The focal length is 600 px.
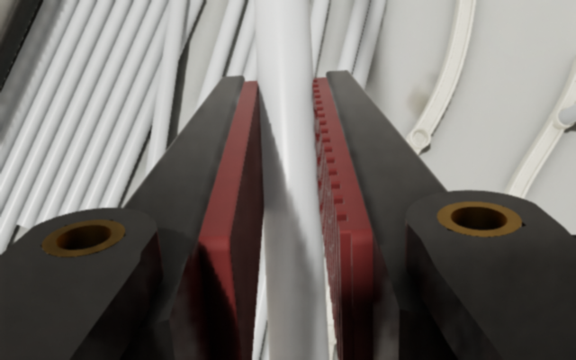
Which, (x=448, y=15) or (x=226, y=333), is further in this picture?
(x=448, y=15)

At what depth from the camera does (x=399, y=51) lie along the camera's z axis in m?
0.449

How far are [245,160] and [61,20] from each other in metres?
0.391

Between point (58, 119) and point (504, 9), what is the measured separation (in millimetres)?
339

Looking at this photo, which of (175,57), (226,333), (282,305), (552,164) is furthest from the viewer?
(552,164)

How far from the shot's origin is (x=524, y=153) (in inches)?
17.48

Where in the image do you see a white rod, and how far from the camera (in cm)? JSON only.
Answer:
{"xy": [159, 135], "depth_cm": 40.1}

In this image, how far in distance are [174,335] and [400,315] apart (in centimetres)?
1.6

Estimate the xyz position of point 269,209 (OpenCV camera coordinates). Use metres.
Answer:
(-0.003, 0.005, 0.112)

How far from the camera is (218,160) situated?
75 millimetres

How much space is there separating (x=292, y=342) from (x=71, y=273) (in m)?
0.072

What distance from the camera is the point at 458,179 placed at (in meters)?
0.437

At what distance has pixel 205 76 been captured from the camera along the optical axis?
42.8cm

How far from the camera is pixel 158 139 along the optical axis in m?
0.400

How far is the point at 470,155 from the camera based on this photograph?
0.440 meters

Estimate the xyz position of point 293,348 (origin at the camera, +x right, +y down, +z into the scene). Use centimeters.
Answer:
(0.1, 3.0, 10.6)

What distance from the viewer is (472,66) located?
17.80 inches

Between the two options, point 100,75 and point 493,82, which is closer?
point 100,75
